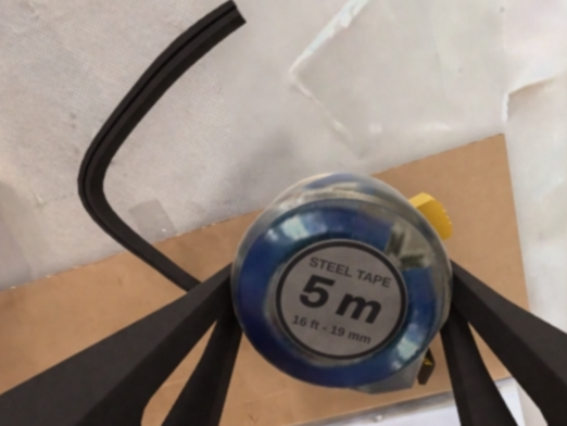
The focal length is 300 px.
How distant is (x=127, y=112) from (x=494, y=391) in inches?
5.88

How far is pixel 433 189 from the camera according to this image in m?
0.137

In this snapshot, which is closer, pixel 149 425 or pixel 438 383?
pixel 438 383

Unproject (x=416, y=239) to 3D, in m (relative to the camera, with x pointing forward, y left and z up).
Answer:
(0.079, -0.038, -0.007)

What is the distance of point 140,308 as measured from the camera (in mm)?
192

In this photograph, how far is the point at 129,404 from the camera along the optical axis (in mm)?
61

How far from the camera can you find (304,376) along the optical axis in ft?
0.320

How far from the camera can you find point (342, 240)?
8.3 cm

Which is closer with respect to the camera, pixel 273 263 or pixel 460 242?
pixel 273 263

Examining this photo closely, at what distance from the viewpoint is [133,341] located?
0.227 ft

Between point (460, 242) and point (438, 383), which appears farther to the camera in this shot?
point (438, 383)

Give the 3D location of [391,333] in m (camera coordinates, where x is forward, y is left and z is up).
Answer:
(0.087, -0.033, -0.035)

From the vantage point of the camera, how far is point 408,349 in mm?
88

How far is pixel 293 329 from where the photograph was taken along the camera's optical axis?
0.304ft

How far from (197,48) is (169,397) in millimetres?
198

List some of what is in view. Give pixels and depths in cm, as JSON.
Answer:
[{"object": "blue tape measure", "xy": [322, 265], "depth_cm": 8.6}]

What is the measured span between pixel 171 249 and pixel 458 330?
0.145 m
